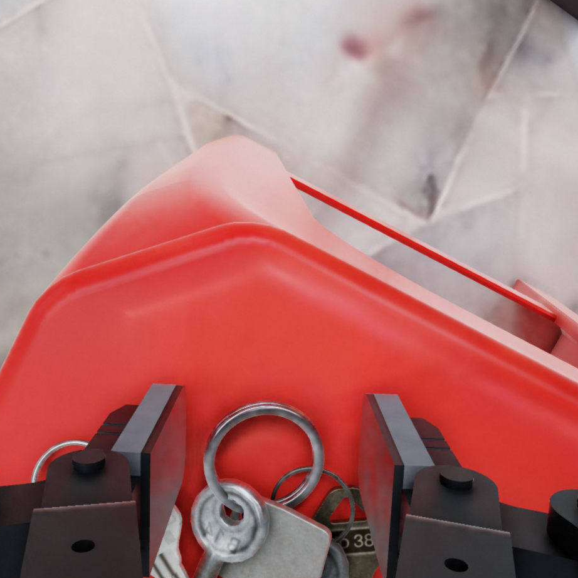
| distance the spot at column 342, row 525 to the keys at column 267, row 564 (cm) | 1.9 |
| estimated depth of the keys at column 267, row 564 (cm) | 15.9 |
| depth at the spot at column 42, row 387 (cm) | 15.9 |
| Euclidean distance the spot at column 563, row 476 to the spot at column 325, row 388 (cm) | 5.9 |
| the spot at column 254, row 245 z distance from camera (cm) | 15.6 |
